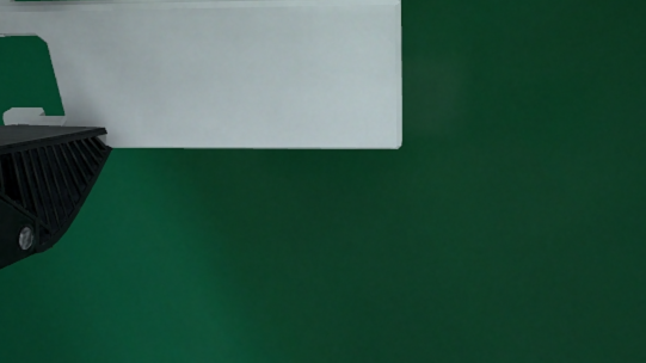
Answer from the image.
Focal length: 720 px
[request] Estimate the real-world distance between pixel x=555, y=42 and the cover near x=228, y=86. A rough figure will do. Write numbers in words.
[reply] Eleven centimetres
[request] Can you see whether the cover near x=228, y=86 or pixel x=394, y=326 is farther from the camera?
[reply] Pixel x=394, y=326
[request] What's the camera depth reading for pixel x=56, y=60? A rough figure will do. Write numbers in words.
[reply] Eighteen centimetres
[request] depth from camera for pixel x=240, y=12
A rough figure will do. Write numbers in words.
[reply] Seventeen centimetres
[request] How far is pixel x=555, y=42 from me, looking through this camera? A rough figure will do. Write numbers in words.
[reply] Twenty-three centimetres
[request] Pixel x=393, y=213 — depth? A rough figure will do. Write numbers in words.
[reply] Twenty-five centimetres
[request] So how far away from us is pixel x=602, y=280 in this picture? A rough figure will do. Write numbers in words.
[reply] Twenty-three centimetres
